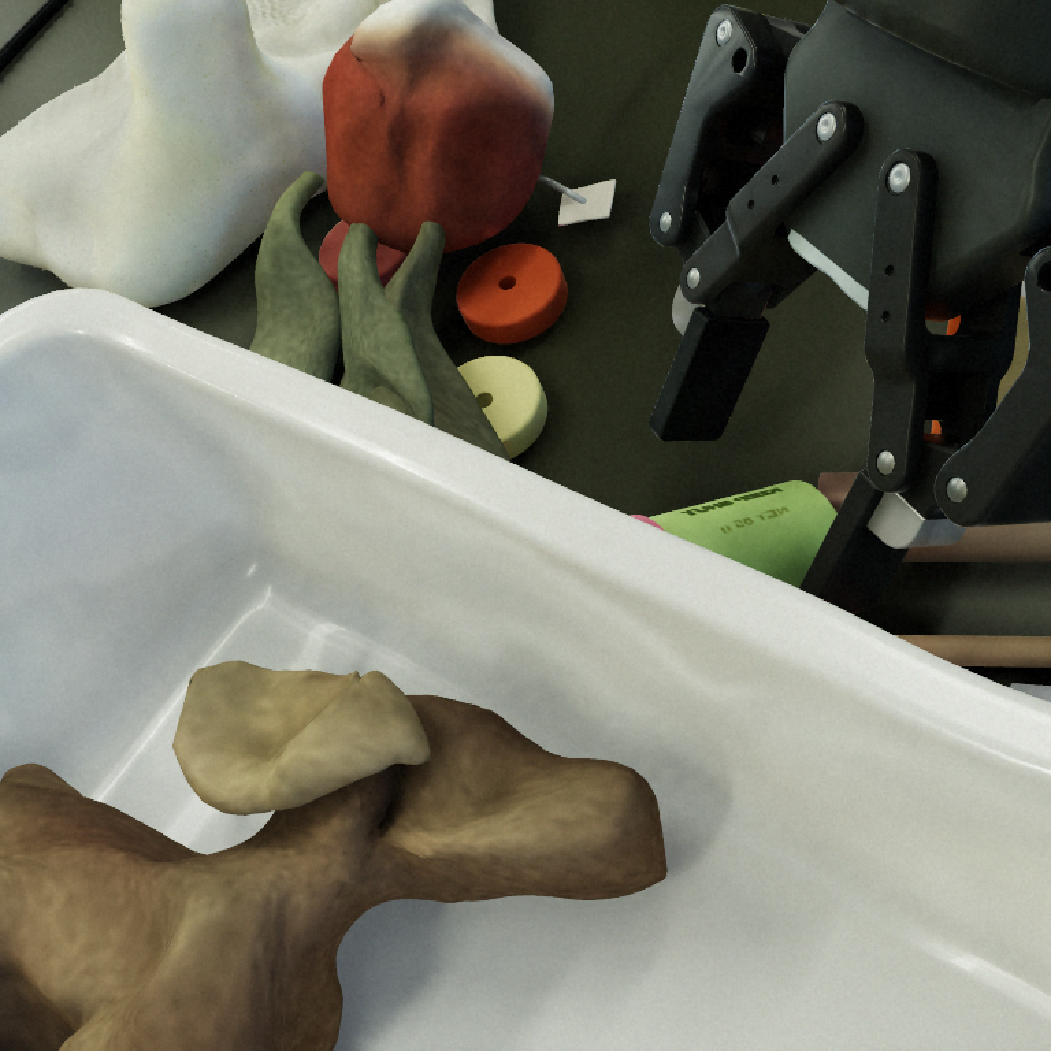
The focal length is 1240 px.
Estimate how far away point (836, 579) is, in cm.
27.9
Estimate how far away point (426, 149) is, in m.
0.380
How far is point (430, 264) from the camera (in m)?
0.394
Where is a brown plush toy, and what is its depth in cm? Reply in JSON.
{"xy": [166, 927], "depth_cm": 26.8}
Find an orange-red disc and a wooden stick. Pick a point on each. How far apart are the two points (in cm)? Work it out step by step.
Orange-red disc: pixel (487, 297), depth ≈ 41.2 cm
Wooden stick: pixel (1016, 657), depth ≈ 31.0 cm
Difference across the image ≈ 18.0 cm
Depth difference = 41.2 - 31.0 = 10.2 cm
Straight-line distance = √(difference across the image² + depth difference²) = √(18.0² + 10.2²) = 20.7 cm
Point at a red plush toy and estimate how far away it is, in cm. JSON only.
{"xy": [463, 152], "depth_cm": 38.4}
